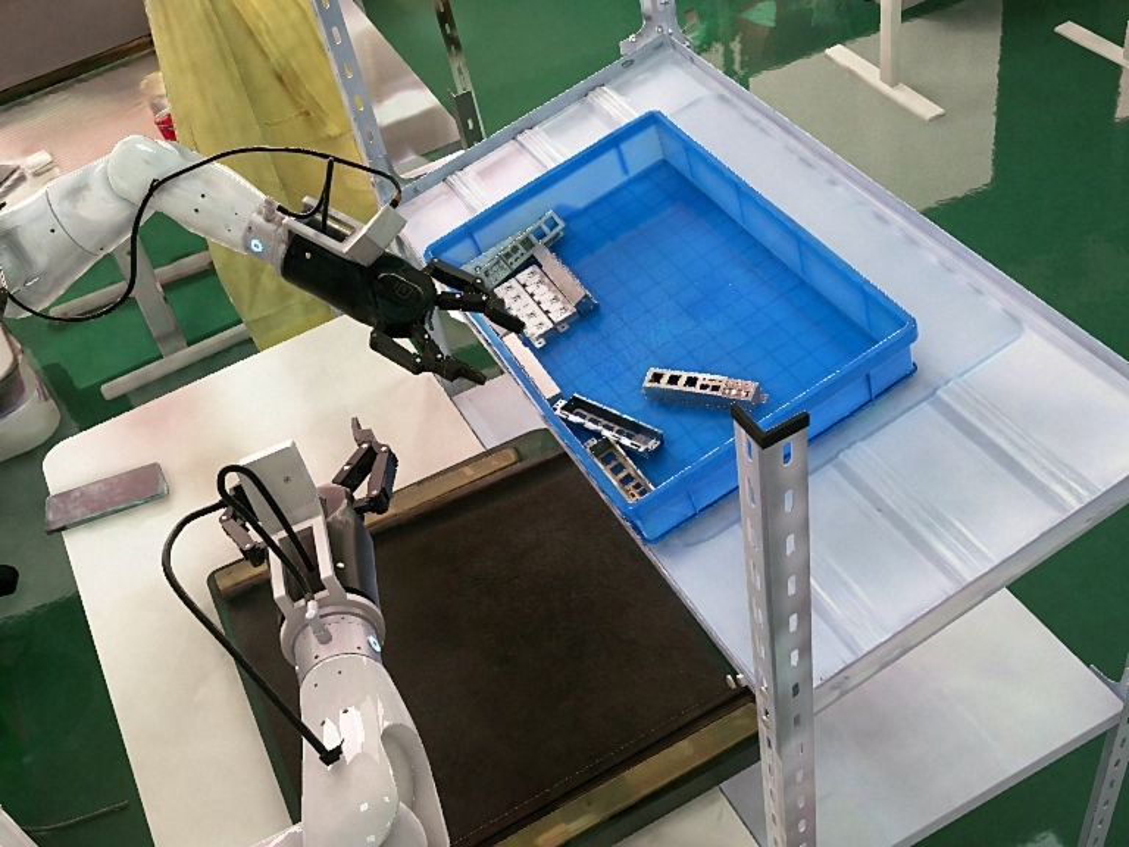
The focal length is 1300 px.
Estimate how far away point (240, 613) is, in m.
1.677
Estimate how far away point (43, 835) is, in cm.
230.4
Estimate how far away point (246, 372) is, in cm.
208.5
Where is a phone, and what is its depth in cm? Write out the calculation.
Position in the image: (144, 480)
Edge pixels: (44, 517), (164, 477)
Size in the image = √((164 − 44)² + (517 − 477)²) = 126 px
Actual size ≈ 18.2 cm
Distance from the camera = focal length × actual size ÷ size in the image = 1300 × 18.2 ÷ 126 = 187.8 cm
